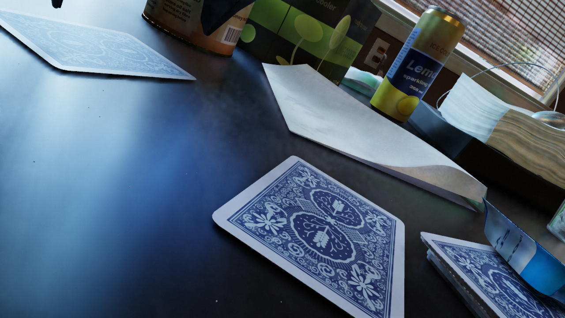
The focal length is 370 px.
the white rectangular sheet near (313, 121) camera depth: 27 cm
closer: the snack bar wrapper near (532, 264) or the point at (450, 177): the snack bar wrapper near (532, 264)
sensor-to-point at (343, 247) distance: 13 cm
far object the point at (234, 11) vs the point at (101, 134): the point at (234, 11)
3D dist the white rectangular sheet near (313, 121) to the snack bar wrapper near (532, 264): 16 cm
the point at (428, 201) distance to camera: 24 cm
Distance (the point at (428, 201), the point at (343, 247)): 13 cm
